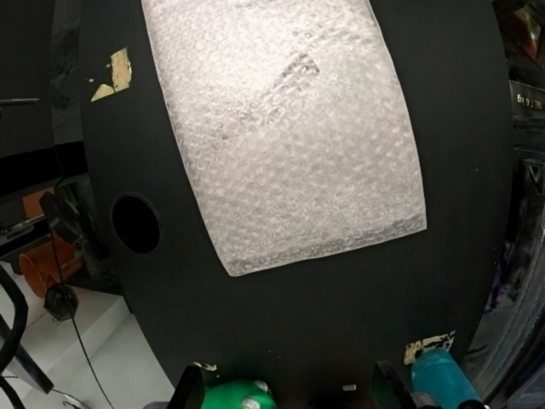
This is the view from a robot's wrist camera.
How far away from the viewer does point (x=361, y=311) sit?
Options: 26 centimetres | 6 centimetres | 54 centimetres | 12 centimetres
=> 26 centimetres
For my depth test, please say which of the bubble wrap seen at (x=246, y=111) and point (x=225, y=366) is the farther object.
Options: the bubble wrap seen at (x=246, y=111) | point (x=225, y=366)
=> point (x=225, y=366)
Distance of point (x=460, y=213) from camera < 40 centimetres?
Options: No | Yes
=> Yes
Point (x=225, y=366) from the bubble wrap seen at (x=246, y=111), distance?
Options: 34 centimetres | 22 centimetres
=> 34 centimetres
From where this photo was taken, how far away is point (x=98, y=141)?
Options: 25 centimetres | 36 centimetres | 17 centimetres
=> 25 centimetres
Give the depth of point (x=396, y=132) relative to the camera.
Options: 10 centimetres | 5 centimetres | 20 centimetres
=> 20 centimetres
